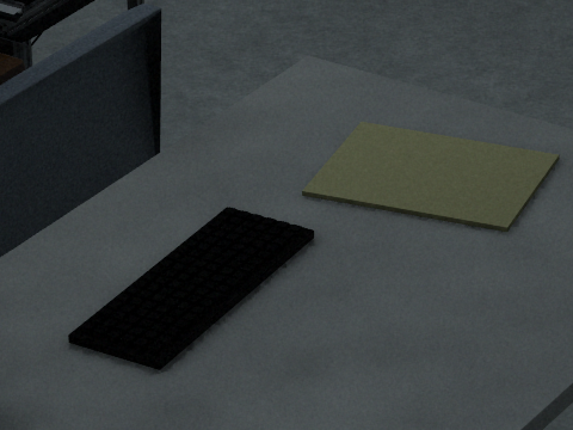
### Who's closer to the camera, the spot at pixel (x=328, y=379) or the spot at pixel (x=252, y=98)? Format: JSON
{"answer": "spot at pixel (x=328, y=379)"}

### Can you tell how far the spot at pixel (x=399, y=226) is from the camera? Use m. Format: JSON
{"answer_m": 3.73}

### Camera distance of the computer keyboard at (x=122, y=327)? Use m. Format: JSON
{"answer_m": 3.49}

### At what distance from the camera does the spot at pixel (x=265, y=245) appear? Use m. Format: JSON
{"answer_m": 3.66}

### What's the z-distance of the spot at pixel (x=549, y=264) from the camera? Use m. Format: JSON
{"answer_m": 3.64}

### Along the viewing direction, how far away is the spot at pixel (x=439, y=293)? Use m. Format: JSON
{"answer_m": 3.58}

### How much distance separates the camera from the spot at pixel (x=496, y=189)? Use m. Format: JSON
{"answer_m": 3.79}

